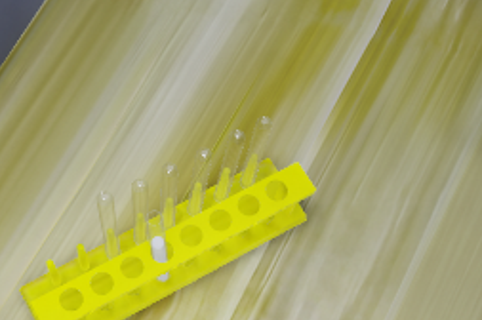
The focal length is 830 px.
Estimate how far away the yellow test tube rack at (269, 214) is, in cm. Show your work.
Actual size ~ 29.2 cm
Edge pixels: (34, 317), (303, 171)
Apparent size = sqrt((303 - 34)**2 + (317 - 171)**2) = 306 px
Depth = focal length * actual size / apparent size = 830 * 29.2 / 306 = 79.2 cm
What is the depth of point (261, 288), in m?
0.855
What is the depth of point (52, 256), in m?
0.866
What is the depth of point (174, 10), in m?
0.966
